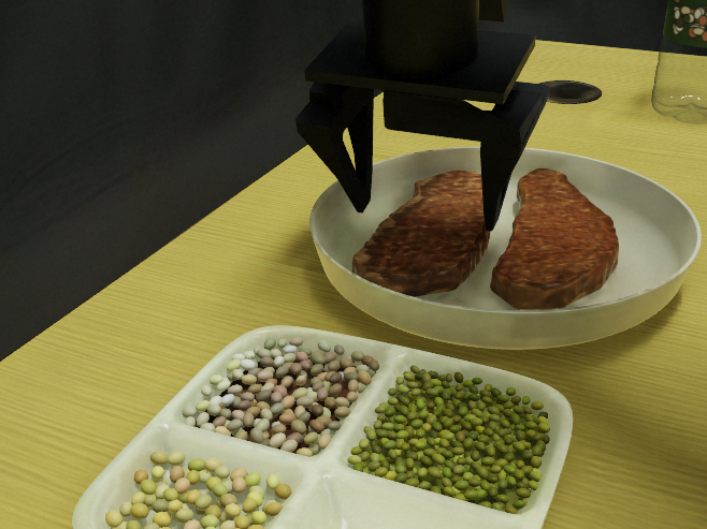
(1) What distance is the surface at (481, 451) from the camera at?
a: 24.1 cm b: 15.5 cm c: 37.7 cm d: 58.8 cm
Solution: c
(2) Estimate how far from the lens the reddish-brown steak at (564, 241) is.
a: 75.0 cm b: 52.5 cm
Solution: b
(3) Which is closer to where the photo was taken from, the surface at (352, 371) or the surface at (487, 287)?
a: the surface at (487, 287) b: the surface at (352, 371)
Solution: b
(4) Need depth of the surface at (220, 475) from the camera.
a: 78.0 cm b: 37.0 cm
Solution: b
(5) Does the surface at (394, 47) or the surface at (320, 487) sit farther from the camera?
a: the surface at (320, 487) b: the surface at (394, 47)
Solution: b
